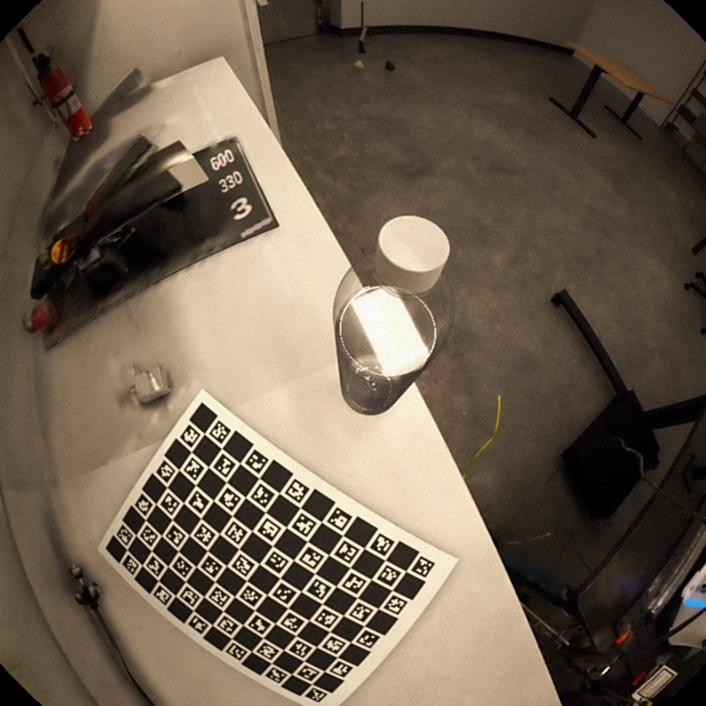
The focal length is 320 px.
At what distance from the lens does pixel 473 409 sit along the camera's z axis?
49.44 inches

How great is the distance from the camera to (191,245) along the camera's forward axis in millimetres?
464

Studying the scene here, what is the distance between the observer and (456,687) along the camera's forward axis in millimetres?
266

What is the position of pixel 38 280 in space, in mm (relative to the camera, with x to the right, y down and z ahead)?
(-525, -120, 348)

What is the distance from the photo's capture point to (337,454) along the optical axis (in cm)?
37.7

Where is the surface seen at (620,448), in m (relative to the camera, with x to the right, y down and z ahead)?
(1.140, 0.406, 1.011)

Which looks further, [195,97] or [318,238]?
[195,97]

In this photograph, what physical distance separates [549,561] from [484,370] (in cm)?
93.7

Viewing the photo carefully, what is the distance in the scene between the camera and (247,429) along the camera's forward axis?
37.7cm

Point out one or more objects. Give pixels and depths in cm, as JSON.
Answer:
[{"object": "fire extinguisher", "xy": [79, 128], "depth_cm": 58.9}, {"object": "checkerboard calibration board", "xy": [198, 524], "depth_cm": 32.9}, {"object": "plastic water bottle", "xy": [420, 326], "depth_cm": 15.0}]

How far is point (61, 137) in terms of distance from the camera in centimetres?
58.7

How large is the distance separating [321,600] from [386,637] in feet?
0.321

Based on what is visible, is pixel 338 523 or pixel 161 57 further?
pixel 161 57

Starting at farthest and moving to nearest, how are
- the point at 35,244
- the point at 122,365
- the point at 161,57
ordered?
the point at 161,57 → the point at 35,244 → the point at 122,365

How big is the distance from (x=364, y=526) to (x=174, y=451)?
0.837 feet

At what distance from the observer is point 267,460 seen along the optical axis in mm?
365

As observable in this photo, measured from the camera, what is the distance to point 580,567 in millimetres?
1017

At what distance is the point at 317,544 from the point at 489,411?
43.49 inches
